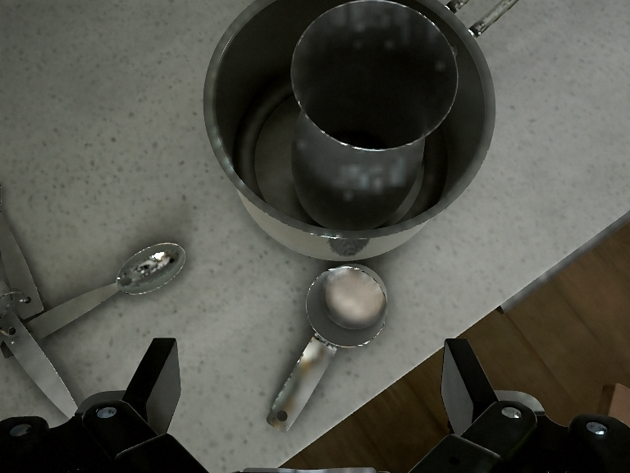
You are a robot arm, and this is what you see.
The additional distance from the camera to the silver scoop at (352,305), beyond point (499,447), is 28 cm.
The silver measuring spoons at (158,257) sits 43 cm from the camera.
Point (303,94) sits 31 cm from the camera.
The estimated depth of the silver cup at (349,99) from the camera is 40 cm.
From the silver cup at (349,99) to the silver scoop at (352,305) it is 14 cm.
Comparing point (420,102) with point (408,458), the object at greater depth is point (408,458).
When point (604,262) and point (352,342) are compared by camera distance, the farther is point (604,262).
